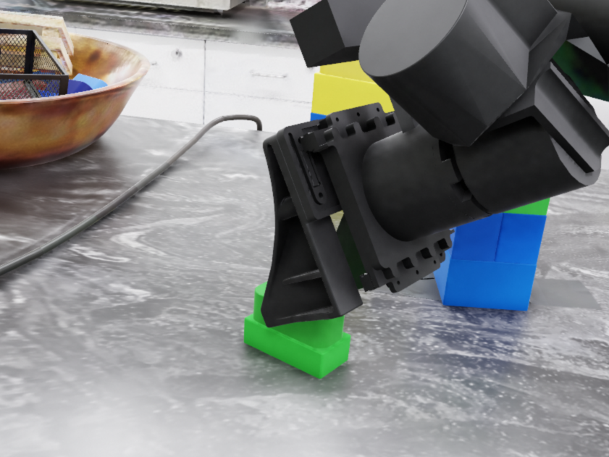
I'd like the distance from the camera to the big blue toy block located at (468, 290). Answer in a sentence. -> In this image, the depth of the big blue toy block located at (468, 290) is roughly 58.3cm.
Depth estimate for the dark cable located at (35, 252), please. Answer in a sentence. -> The estimated depth of the dark cable located at (35, 252) from the camera is 60.6cm.
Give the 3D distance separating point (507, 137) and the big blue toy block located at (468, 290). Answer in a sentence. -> From point (507, 137) to the big blue toy block located at (468, 290) it is 24.4cm.
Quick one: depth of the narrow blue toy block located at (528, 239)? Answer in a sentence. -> The image puts the narrow blue toy block located at (528, 239) at a depth of 56.6cm.
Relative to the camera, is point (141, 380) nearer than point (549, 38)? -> No
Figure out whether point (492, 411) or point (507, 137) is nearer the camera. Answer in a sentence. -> For point (507, 137) versus point (492, 411), closer to the camera is point (507, 137).
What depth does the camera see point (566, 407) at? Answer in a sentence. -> Judging by eye, point (566, 407) is 47.7cm from the camera.
